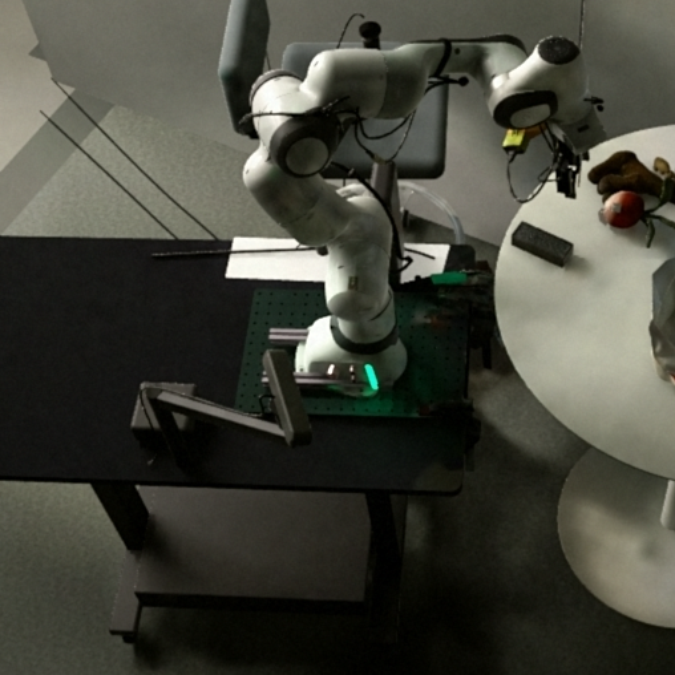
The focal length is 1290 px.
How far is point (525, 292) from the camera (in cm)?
263.4
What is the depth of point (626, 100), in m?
3.305
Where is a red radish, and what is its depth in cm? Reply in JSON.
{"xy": [631, 210], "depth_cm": 264.9}
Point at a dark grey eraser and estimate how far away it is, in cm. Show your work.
Pixel: (553, 243)
Endpoints: (513, 231), (569, 256)
Size in the image = √((569 − 513)² + (256 − 231)²) = 61 px
True size ≈ 13.2 cm
Depth = focal length × true size ÷ size in the image = 1290 × 13.2 ÷ 61 = 279.1 cm
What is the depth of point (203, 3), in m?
3.827
